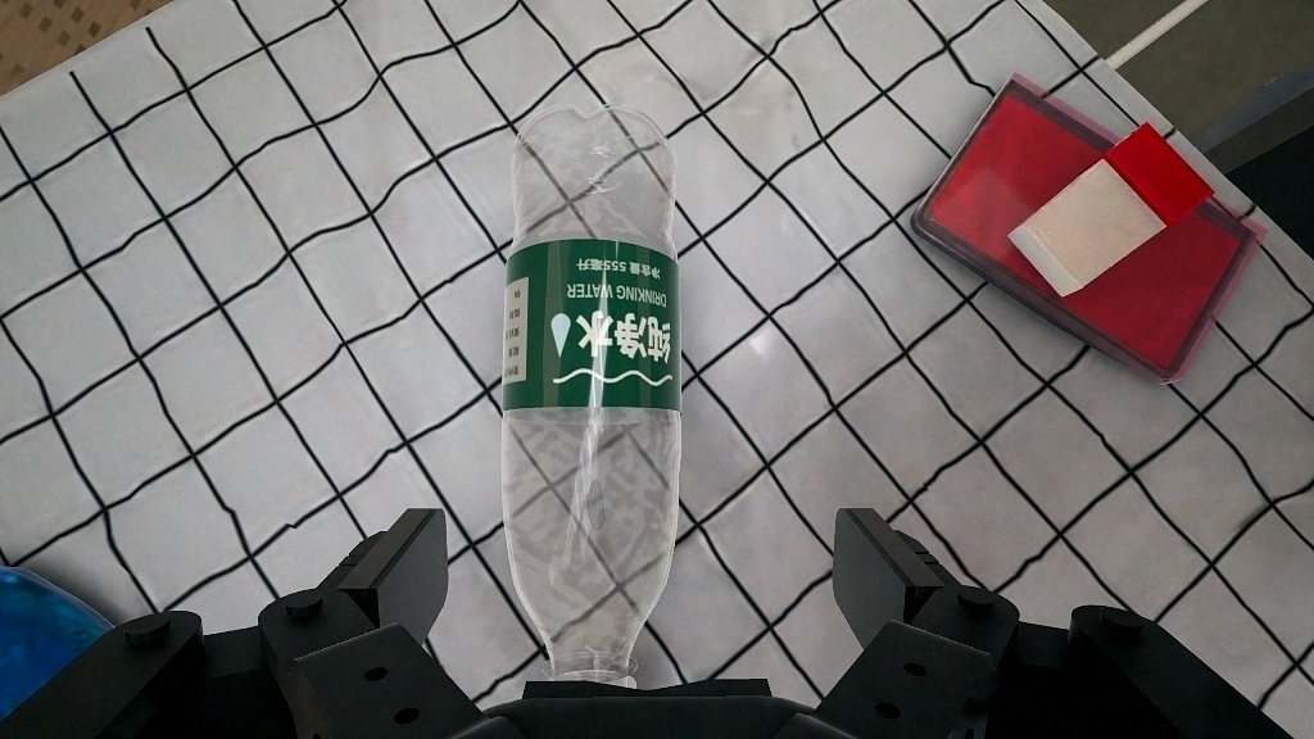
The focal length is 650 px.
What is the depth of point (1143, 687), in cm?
8.1
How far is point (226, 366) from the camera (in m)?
0.27
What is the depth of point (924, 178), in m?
0.29
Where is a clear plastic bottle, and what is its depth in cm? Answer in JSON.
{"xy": [605, 303], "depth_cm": 20.8}
